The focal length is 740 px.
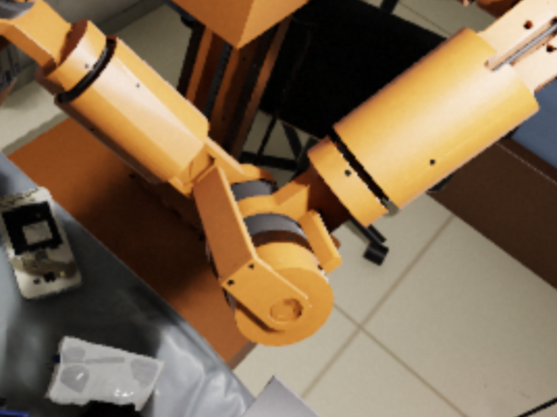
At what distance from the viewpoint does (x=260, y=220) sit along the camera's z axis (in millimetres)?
588

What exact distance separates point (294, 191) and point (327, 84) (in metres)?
0.880

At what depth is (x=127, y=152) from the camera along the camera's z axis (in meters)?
0.573

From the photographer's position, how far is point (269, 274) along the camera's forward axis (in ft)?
1.764

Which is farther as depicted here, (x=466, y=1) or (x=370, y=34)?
(x=370, y=34)

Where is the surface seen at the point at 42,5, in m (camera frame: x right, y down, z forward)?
(-0.178, -0.153, 0.530)

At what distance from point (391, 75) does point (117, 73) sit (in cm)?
104.0

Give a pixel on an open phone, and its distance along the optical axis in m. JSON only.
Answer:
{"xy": [28, 241], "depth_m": 0.866}

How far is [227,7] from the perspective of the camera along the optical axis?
2.479 feet

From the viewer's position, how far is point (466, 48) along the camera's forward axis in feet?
1.827

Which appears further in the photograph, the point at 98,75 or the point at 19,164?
the point at 19,164

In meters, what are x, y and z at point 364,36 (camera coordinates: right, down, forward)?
(0.177, -0.358, 1.556)

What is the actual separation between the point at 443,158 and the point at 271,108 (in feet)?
2.863

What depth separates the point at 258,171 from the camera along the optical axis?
655 millimetres

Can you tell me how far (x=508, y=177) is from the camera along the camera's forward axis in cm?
190.5

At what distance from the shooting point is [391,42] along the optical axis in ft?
5.139

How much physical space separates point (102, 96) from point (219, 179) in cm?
12.6

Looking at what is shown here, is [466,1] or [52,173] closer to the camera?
[466,1]
